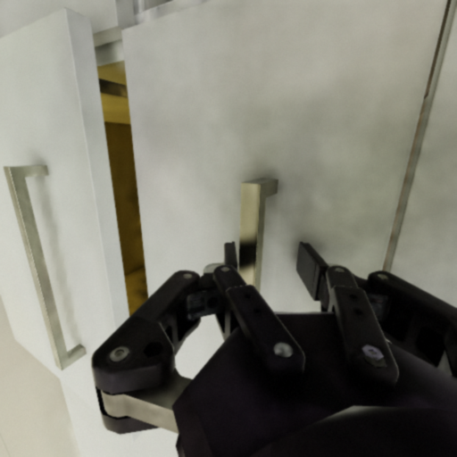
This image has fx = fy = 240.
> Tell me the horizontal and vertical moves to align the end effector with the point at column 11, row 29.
Approximately 27.4 cm left and 19.5 cm up.
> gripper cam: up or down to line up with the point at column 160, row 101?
Needs to go up.
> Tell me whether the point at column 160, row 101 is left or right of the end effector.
Going by the photo, left.
